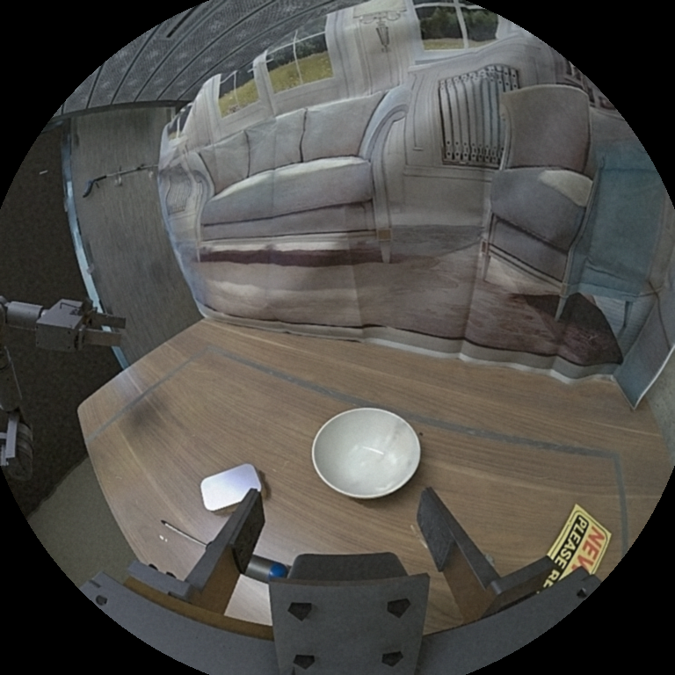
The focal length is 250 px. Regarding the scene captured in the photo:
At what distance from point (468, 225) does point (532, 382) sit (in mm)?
365

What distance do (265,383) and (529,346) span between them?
58.1 centimetres

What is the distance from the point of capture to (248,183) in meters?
0.54

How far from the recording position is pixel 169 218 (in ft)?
2.36

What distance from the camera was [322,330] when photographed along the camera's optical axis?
0.63 m

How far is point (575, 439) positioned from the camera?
28.2 centimetres

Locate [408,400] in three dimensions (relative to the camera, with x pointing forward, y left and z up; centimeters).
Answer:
(44.5, -13.3, -11.8)

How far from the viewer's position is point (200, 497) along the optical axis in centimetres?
28.8

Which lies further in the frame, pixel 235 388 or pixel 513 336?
pixel 235 388

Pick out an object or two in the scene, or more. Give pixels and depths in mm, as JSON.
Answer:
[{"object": "white bowl", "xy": [355, 436], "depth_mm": 360}]

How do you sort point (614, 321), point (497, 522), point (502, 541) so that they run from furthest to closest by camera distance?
point (614, 321) → point (497, 522) → point (502, 541)

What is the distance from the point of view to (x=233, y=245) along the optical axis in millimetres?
613

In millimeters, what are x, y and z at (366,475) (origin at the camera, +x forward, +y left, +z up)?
(318, -41, -197)

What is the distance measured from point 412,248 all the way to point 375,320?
0.20 metres

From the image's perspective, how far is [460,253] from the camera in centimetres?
40.0

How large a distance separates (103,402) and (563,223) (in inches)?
43.89

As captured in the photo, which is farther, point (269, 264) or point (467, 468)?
point (269, 264)

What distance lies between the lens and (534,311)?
0.37 meters
